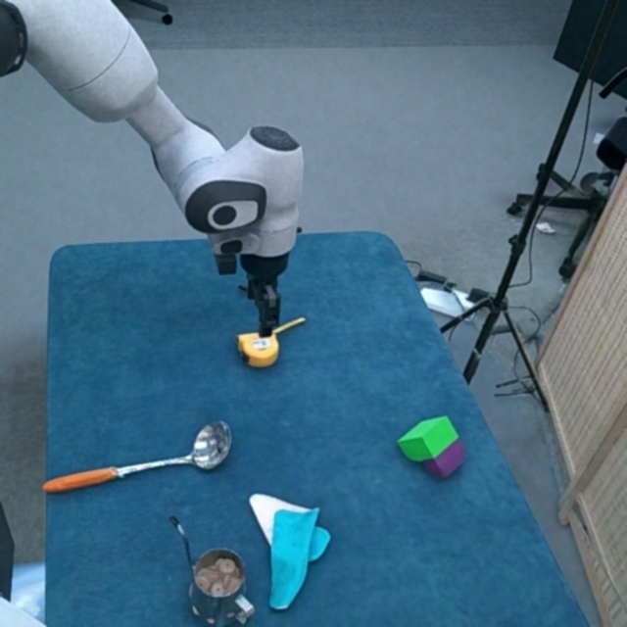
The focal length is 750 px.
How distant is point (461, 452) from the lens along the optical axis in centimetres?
116.9

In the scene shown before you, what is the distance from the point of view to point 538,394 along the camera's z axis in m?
2.322

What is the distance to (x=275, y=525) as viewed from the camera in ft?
3.470

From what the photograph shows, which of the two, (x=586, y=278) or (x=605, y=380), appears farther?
(x=586, y=278)

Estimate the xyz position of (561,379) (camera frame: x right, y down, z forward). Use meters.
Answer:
(0.716, 0.191, 2.167)

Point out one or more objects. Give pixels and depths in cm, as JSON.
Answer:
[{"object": "tripod stand", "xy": [496, 299], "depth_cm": 196.4}, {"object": "silver ladle", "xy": [208, 438], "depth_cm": 115.4}, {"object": "silver metal pitcher", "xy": [216, 611], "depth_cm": 93.2}, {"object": "yellow tape measure", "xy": [248, 348], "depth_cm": 127.5}]

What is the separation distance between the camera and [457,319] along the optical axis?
2185 mm

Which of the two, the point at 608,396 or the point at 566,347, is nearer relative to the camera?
the point at 608,396

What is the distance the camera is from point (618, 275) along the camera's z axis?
1.889 metres

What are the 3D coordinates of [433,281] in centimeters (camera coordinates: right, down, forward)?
(43.4, -11.5, 272.1)

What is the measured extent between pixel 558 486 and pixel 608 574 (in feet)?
1.092

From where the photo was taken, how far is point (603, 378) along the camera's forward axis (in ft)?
6.271

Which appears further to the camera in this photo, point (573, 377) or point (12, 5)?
point (573, 377)

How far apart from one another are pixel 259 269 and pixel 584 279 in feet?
4.213

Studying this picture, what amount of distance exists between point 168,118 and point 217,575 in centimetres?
60.3

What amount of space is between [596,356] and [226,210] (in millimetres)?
1322

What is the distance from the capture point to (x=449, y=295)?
2649mm

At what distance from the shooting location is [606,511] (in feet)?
6.012
